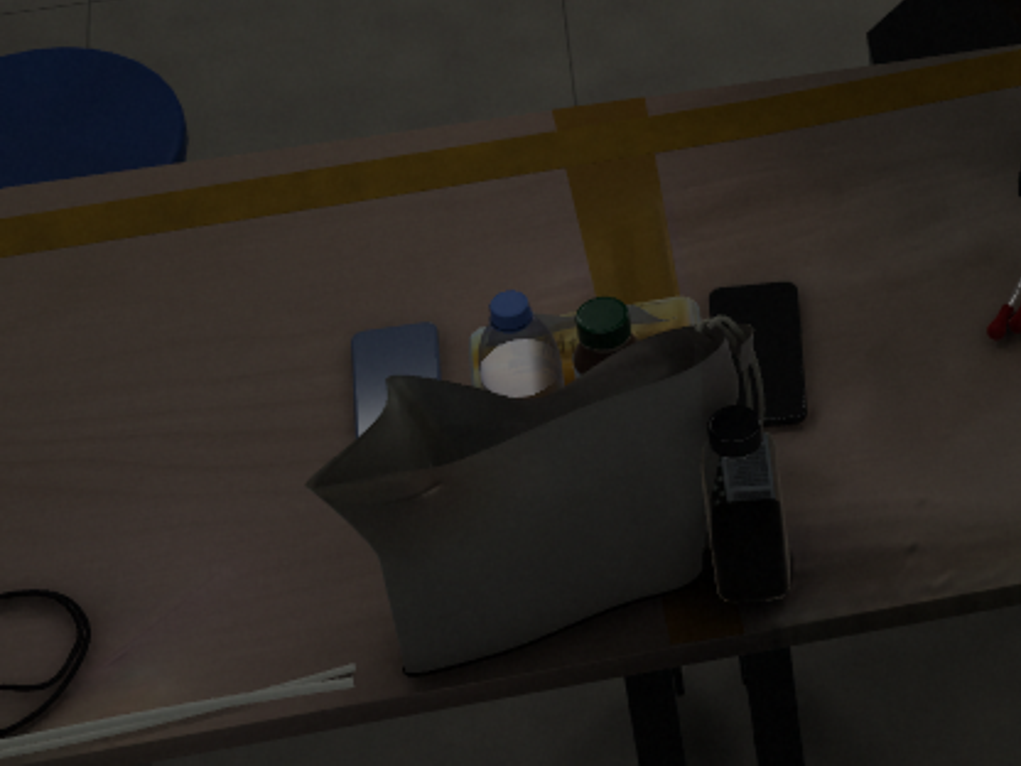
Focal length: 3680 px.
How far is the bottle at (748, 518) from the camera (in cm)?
284.2
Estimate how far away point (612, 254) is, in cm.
318.3
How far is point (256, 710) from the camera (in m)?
2.836
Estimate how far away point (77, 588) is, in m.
2.945
